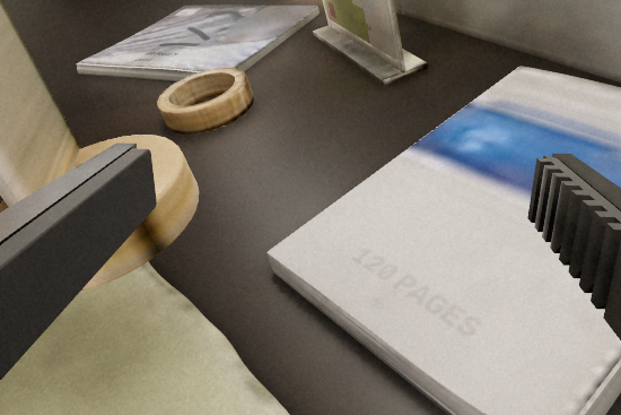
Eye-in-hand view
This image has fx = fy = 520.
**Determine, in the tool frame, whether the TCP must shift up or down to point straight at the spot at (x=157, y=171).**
down

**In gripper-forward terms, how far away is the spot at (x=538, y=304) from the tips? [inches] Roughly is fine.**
6

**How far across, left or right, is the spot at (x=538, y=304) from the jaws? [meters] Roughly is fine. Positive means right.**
0.10

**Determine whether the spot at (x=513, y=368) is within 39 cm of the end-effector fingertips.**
Yes.

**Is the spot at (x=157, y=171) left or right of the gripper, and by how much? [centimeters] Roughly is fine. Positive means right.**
-10

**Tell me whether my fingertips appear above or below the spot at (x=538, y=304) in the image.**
Above.

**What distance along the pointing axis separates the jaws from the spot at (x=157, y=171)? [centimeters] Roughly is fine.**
17

